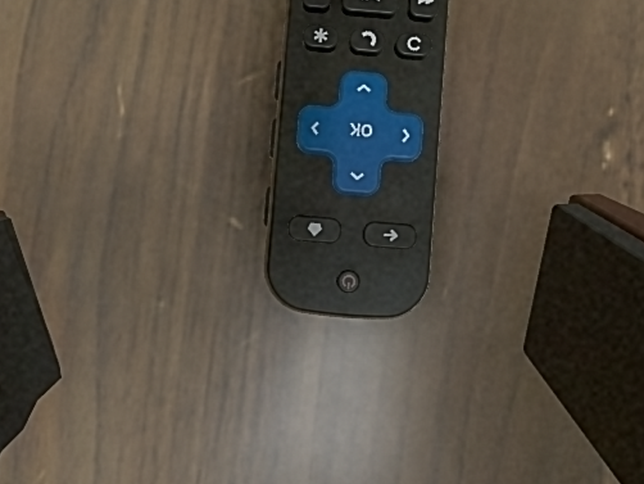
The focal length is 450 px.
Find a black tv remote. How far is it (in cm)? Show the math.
Pixel: (348, 158)
Opposite edges: (283, 27), (446, 38)
Size in pixels = sqrt((446 - 283)^2 + (38 - 27)^2) = 163 px
Actual size ≈ 3.9 cm
Distance from the camera = focal length * actual size / size in pixels = 450 * 3.9 / 163 = 10.8 cm
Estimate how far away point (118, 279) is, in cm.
12.3
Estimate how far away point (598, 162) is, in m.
0.126
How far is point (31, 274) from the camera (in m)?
0.122
